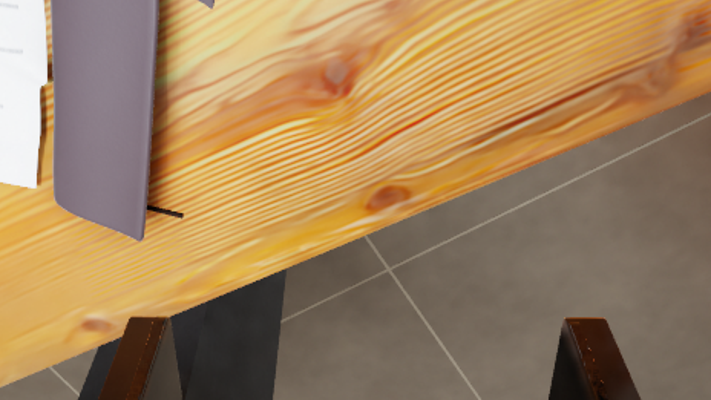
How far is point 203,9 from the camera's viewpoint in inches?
11.95

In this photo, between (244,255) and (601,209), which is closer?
(244,255)

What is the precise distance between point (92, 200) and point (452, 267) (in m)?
0.961

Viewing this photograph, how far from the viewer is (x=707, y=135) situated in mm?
1134

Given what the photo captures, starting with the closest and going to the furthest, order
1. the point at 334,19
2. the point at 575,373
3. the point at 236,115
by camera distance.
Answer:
the point at 575,373, the point at 334,19, the point at 236,115

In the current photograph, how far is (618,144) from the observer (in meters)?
1.140

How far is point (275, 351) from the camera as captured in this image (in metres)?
0.761

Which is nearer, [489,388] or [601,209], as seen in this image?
[601,209]

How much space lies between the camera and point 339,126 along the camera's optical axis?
0.329m

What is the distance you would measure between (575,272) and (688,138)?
0.870 feet

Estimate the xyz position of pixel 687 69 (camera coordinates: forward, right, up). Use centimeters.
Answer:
(31.8, 13.2, 5.2)

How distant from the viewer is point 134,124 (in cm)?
30.5

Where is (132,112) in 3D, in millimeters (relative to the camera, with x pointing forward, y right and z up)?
(303, -85, 33)

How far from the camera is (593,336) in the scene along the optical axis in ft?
0.430

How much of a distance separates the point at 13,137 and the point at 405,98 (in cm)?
16.2

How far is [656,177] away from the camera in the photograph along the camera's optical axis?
1167 millimetres

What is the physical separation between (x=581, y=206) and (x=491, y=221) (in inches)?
5.33
